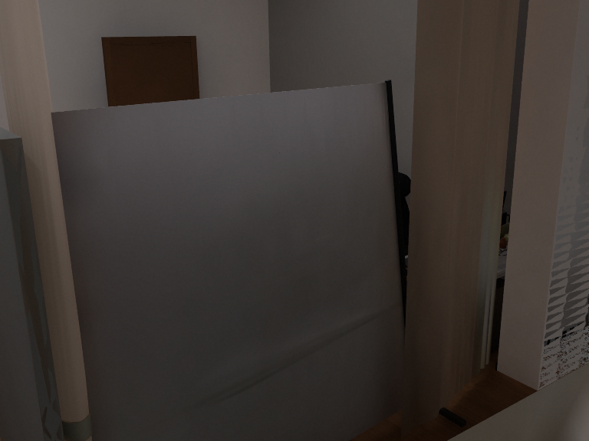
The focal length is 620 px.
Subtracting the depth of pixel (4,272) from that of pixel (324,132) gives 62cm.
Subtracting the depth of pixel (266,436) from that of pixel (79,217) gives -80cm.
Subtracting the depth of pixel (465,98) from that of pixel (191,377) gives -61cm.
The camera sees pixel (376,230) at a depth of 305cm.
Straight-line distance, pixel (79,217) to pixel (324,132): 111cm.
